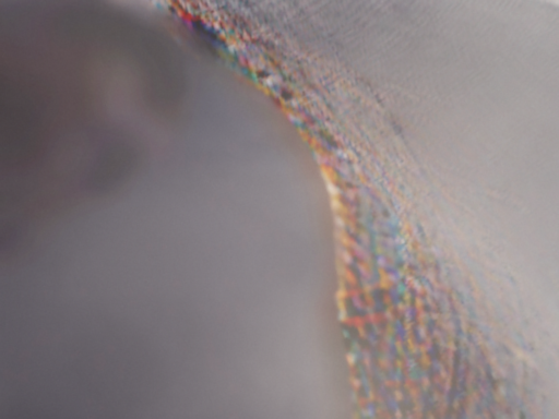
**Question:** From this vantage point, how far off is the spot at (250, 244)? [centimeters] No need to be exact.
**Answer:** About 29cm.

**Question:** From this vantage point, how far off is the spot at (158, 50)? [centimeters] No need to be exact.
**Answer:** About 29cm.

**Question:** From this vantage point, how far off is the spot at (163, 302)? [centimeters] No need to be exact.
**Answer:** About 29cm.

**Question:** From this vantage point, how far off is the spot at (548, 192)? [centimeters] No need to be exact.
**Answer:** About 25cm.

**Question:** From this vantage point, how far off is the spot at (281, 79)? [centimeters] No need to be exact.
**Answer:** About 30cm.

